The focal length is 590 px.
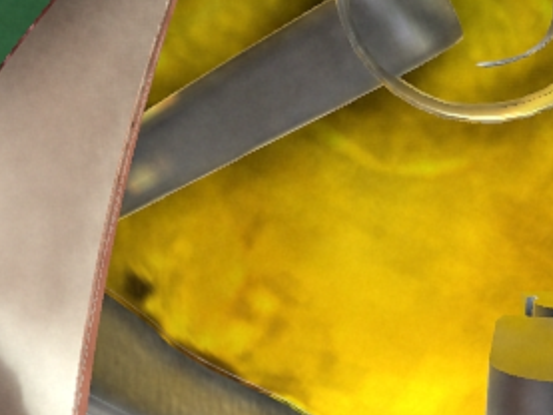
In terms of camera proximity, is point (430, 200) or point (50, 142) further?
point (430, 200)

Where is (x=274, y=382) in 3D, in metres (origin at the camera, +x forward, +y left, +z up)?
(0.149, 0.002, -0.045)

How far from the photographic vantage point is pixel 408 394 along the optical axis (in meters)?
0.152

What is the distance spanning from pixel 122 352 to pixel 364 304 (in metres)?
0.060

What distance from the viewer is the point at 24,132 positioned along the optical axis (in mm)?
68

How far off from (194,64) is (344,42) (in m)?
0.034

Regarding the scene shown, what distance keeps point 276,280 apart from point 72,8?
0.300ft

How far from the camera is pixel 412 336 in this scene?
146mm

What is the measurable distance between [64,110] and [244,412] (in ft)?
0.341

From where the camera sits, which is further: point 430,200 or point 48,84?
point 430,200

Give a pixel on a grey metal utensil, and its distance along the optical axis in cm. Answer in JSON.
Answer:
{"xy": [184, 130], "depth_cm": 12.8}

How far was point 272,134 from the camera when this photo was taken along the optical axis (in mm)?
126

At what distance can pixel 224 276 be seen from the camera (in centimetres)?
14.4

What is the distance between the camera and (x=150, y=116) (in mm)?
128

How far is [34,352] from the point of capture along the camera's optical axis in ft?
0.266

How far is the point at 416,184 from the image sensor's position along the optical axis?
5.14 inches

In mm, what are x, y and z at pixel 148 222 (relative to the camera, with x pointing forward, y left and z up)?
(146, 32, -4)
